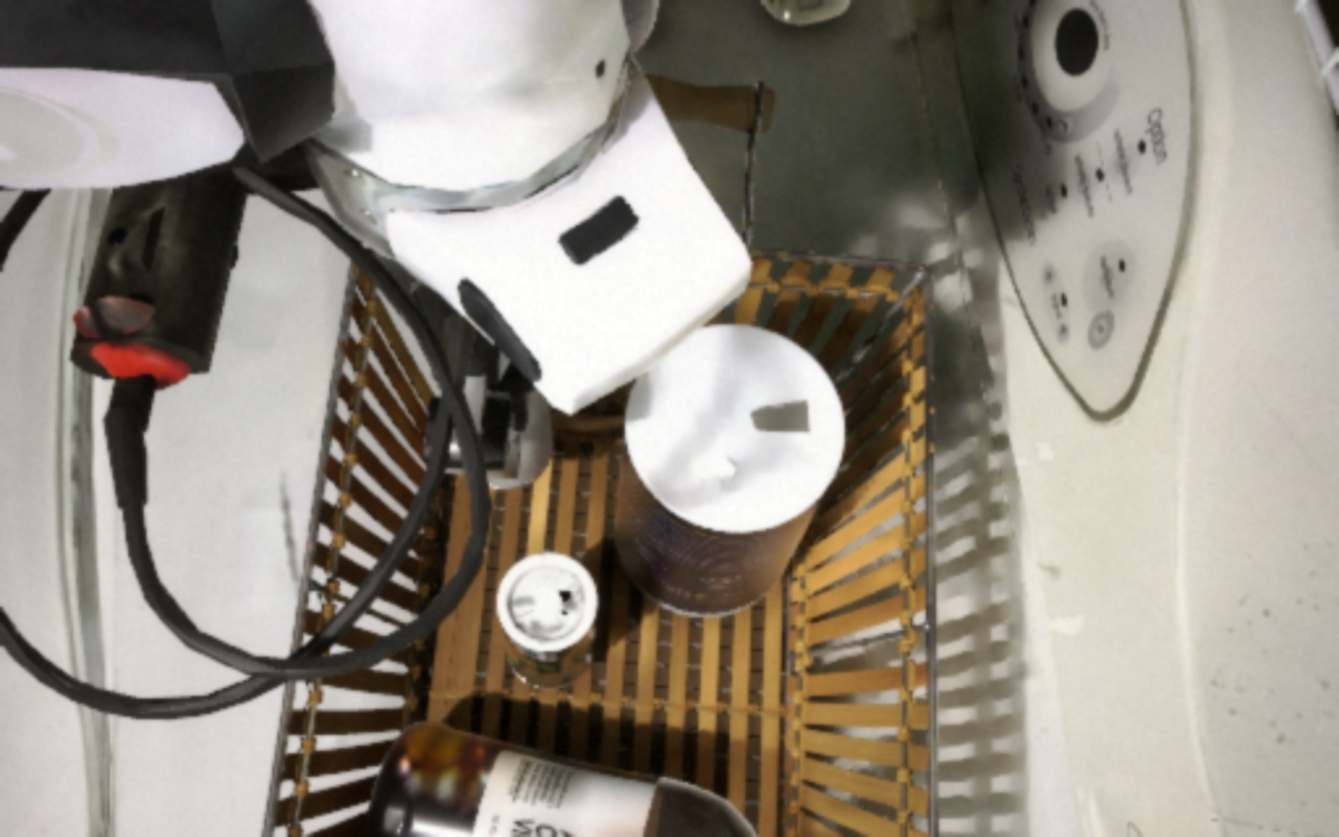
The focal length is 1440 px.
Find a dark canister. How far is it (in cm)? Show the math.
Location: (686, 485)
Edges: (620, 460), (831, 482)
Apparent size = √((831 − 620)² + (482 − 460)²) = 212 px
Real size ≈ 8.3 cm
Distance from the camera = focal length × real size ÷ apparent size = 1440 × 8.3 ÷ 212 = 56.4 cm
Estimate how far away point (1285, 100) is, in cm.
62.5
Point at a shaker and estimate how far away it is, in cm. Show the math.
Location: (537, 589)
Edges: (502, 630), (595, 611)
Apparent size = √((595 − 502)² + (630 − 611)²) = 95 px
Real size ≈ 3.8 cm
Distance from the camera = focal length × real size ÷ apparent size = 1440 × 3.8 ÷ 95 = 57.6 cm
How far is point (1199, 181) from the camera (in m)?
0.621
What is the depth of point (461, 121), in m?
0.324
